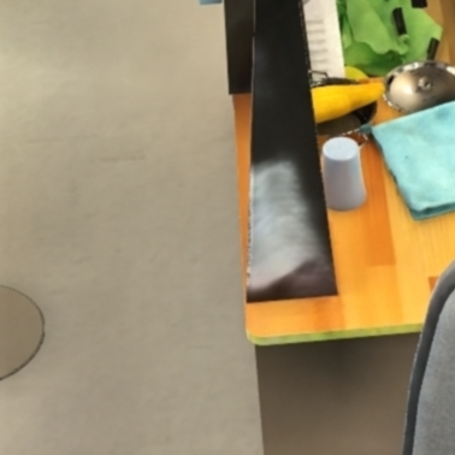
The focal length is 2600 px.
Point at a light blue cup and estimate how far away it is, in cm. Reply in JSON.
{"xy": [344, 153], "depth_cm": 269.2}
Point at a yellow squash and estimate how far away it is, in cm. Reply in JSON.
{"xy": [342, 96], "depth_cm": 279.1}
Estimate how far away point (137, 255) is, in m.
3.512
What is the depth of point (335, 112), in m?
2.794
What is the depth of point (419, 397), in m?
2.049
